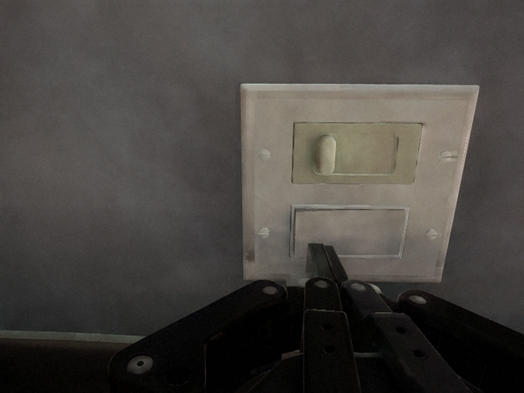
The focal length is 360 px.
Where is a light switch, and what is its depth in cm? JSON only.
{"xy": [349, 239], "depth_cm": 20.8}
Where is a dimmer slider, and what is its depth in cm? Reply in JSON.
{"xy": [323, 141], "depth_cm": 18.3}
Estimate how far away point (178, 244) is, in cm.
21.9
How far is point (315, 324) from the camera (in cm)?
9.6
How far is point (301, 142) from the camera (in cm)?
19.0
